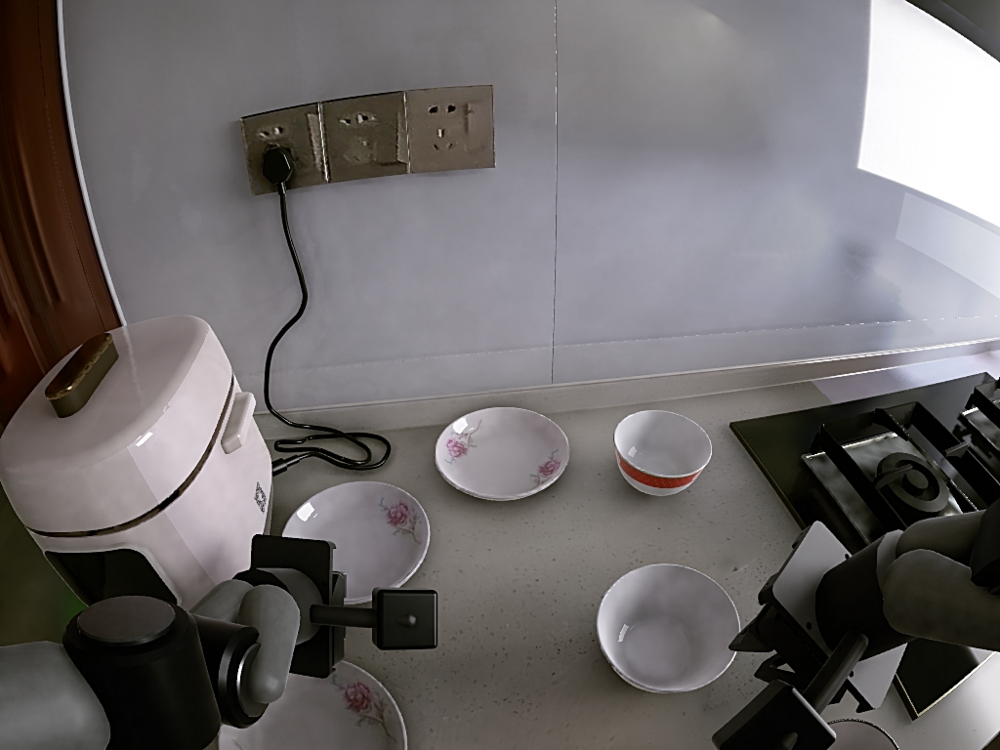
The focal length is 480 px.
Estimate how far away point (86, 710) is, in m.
0.099
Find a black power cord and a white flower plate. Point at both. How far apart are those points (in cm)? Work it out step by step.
Black power cord: pixel (272, 160), depth ≈ 40.3 cm
White flower plate: pixel (502, 472), depth ≈ 53.6 cm
Gap across the image ≈ 38.8 cm
Depth gap = 53.6 - 40.3 = 13.3 cm
Distance = √(gap across the image² + depth gap²) = √(38.8² + 13.3²) = 41.0 cm
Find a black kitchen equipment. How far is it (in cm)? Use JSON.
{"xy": [864, 489], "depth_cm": 40.7}
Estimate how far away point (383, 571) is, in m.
0.423
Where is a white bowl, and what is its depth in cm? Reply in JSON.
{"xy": [681, 638], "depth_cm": 34.8}
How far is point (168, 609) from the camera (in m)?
0.155
